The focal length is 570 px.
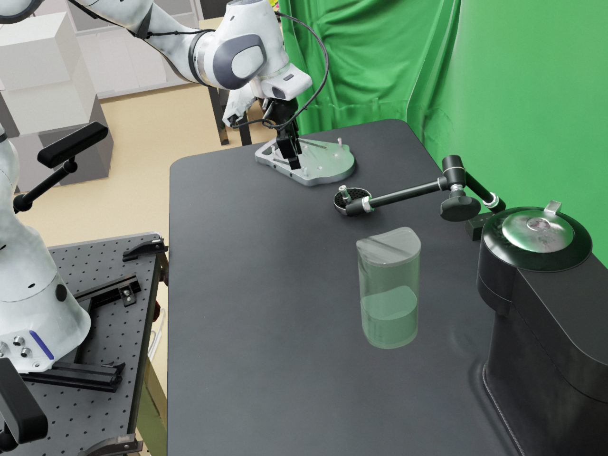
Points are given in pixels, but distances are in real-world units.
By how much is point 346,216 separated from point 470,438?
1.978ft

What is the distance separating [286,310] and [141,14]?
58.7 cm

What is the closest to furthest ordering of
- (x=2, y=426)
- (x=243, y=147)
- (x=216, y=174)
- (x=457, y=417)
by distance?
(x=457, y=417), (x=2, y=426), (x=216, y=174), (x=243, y=147)

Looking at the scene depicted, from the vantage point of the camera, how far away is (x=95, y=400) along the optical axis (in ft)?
3.224

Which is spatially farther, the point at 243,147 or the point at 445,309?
the point at 243,147

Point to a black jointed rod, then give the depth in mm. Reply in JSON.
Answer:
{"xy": [463, 211], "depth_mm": 997}

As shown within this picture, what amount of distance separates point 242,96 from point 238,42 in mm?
151

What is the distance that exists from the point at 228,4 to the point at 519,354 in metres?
0.763

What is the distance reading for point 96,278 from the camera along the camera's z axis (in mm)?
1243

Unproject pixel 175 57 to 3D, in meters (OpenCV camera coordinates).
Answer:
(-0.235, -0.311, 1.036)

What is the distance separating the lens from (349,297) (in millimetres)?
1124

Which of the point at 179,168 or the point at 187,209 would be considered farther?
the point at 179,168

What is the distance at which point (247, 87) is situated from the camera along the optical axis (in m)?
1.140

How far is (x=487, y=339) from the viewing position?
3.298ft

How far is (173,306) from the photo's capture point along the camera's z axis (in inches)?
45.59

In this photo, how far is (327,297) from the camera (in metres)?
1.130

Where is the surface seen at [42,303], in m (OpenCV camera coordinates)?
(-0.450, 0.130, 0.979)

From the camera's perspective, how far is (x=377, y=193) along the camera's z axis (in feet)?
4.556
